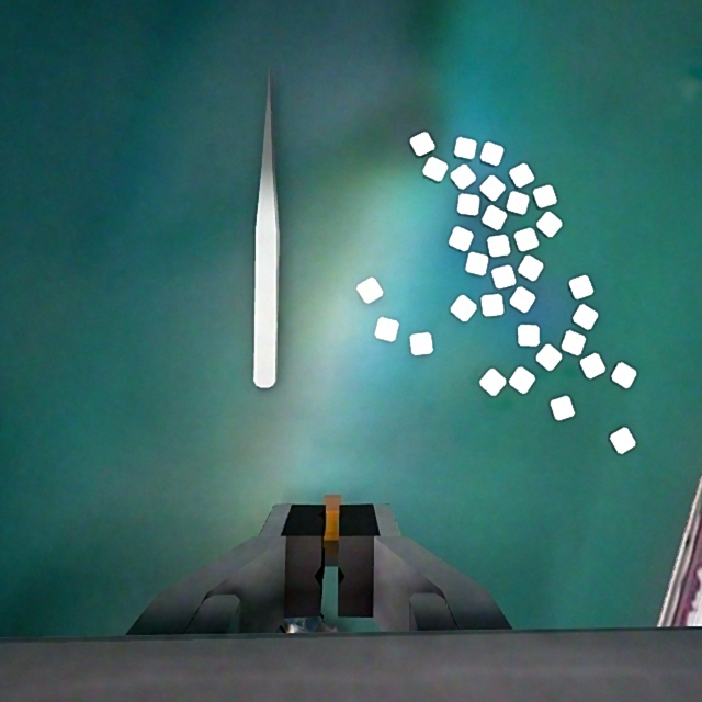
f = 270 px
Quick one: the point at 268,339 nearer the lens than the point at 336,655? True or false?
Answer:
false
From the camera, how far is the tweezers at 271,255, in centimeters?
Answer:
11.7 cm
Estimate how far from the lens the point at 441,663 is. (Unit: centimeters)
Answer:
2.7 cm
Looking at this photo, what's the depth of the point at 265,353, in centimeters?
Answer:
11.7 cm
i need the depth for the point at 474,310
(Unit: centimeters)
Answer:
12.4 cm
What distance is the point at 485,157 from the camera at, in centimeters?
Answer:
12.8 cm
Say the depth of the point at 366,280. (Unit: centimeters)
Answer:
12.3 cm
